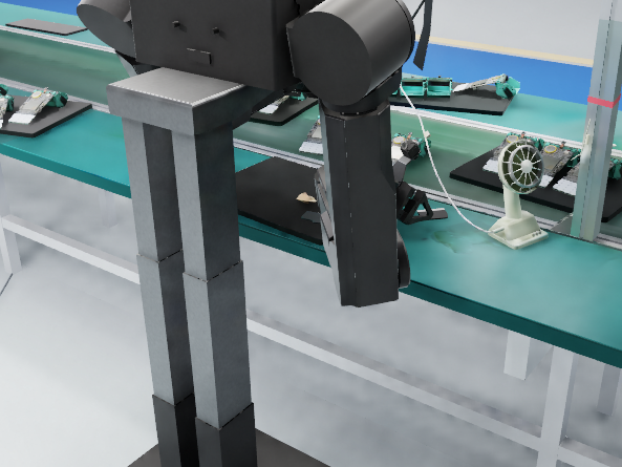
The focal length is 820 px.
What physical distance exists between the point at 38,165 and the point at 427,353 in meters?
1.207

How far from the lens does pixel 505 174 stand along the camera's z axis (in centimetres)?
143.1

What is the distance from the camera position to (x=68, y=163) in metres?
1.882

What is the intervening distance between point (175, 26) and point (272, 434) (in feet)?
4.227

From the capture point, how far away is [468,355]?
93.90 inches

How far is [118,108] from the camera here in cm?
106.5

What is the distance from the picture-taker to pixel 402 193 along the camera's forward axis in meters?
1.492

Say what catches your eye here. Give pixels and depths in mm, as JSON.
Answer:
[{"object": "flat rectangular slab", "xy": [64, 28], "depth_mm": 3061}, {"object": "board", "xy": [506, 83], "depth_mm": 2197}, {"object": "desk fan", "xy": [521, 172], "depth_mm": 1450}]

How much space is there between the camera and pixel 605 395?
6.960 feet

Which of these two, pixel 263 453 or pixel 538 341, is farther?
pixel 263 453

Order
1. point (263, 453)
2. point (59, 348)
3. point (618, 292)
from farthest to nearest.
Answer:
point (59, 348) > point (263, 453) > point (618, 292)

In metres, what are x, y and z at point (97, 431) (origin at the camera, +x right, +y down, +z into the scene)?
(-0.554, 0.514, 2.108)

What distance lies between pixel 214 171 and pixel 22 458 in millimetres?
1300

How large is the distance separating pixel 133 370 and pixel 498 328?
3.617 feet

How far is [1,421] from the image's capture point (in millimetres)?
2150

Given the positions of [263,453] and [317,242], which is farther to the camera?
[263,453]

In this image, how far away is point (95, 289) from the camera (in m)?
2.751

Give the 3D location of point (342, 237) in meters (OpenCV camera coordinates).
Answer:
(0.044, 0.006, 1.138)
